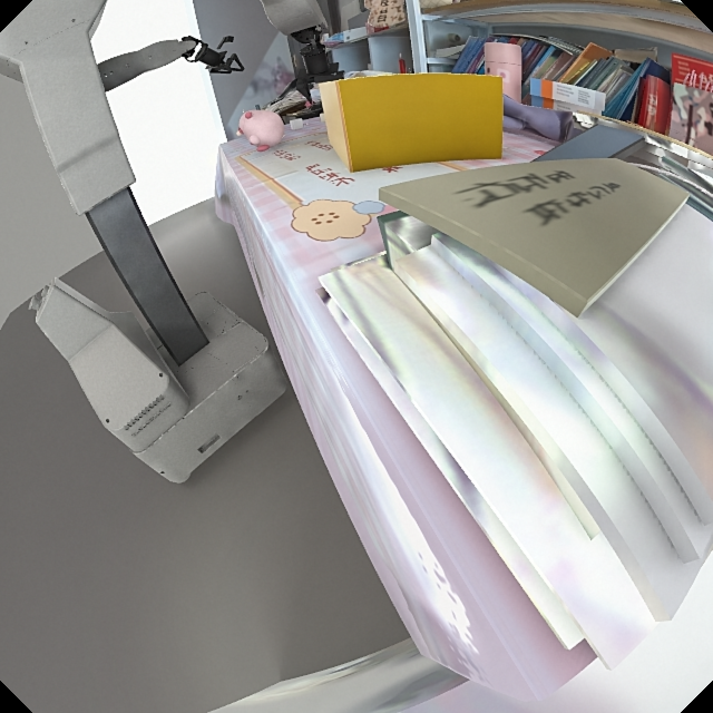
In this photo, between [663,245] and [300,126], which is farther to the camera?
[300,126]

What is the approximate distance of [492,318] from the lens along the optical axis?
3.75 inches

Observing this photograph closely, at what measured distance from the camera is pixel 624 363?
62mm

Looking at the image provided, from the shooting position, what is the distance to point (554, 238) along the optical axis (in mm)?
88

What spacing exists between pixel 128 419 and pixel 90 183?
540 mm

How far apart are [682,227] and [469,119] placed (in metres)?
0.320

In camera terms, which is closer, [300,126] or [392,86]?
[392,86]

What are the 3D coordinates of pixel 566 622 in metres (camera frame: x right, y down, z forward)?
(0.069, 0.087, 0.068)

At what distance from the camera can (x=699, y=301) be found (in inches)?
2.78

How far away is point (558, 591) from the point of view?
68 mm

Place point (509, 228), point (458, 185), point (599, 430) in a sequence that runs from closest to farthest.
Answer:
1. point (599, 430)
2. point (509, 228)
3. point (458, 185)

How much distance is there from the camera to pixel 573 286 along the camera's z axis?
0.236 feet

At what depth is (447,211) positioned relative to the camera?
0.346 feet

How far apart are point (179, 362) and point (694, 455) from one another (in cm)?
103.2

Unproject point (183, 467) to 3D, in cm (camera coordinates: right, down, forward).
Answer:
(-49.3, 31.6, 82.1)

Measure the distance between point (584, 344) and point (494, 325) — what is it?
29 millimetres

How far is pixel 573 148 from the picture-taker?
0.899 feet
